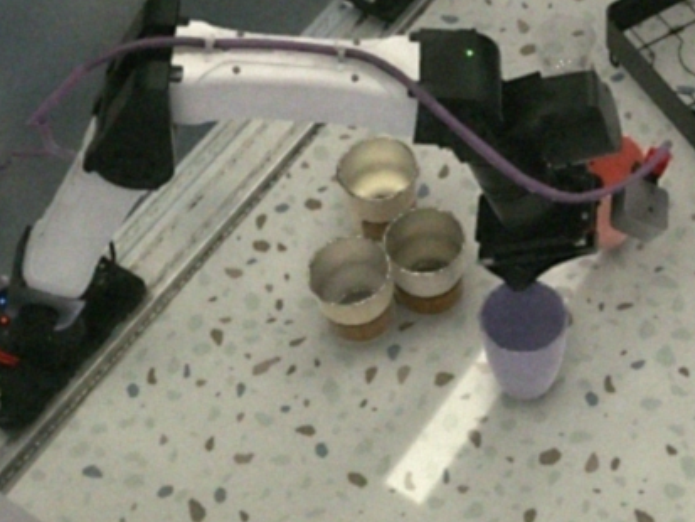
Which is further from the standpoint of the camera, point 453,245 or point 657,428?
point 453,245

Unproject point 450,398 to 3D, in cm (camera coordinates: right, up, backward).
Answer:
(9.6, -12.8, -137.0)

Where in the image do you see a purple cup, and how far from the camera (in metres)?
(509, 325), 1.356 metres

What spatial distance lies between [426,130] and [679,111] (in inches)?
18.27

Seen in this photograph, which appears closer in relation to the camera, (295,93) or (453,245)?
(295,93)

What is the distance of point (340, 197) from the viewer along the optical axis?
4.971 feet

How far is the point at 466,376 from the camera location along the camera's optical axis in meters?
1.38

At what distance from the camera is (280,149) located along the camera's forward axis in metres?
1.56

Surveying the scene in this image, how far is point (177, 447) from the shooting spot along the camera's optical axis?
137.5 cm

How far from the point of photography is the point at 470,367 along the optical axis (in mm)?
1386

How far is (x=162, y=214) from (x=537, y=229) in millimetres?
479

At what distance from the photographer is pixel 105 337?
56.73 inches

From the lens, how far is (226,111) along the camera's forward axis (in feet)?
3.58

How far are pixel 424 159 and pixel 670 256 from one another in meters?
0.28

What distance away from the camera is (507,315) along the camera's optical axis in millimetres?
1344

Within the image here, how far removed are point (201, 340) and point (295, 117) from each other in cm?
40.1

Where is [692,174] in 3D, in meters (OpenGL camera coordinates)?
(0.350, 0.088, -1.482)

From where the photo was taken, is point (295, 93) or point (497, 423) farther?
point (497, 423)
